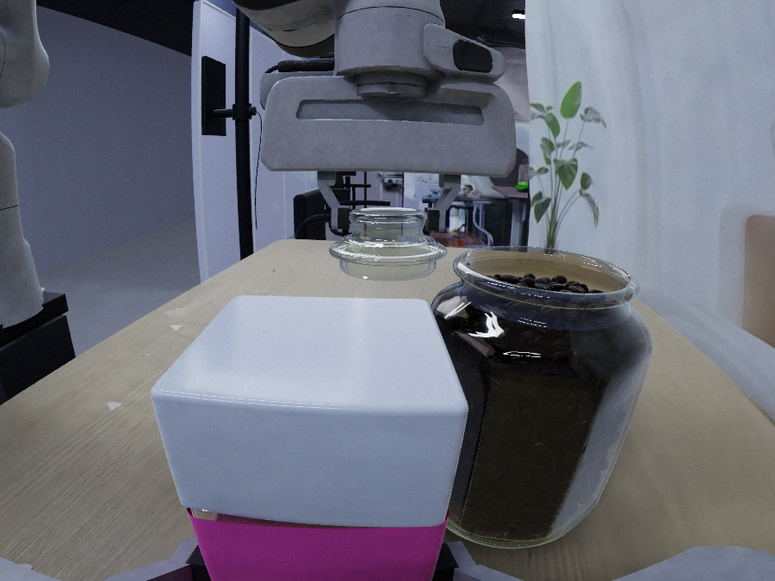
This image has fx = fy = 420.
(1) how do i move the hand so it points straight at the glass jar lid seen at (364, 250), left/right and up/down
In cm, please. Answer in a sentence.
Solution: In the plane perpendicular to the gripper's axis, the tool must move to align with the glass jar lid seen at (364, 250) by 2.5 cm right and 12.7 cm up.
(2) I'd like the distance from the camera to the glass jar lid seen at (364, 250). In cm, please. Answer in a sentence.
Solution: The glass jar lid seen at (364, 250) appears at a camera distance of 30.7 cm.
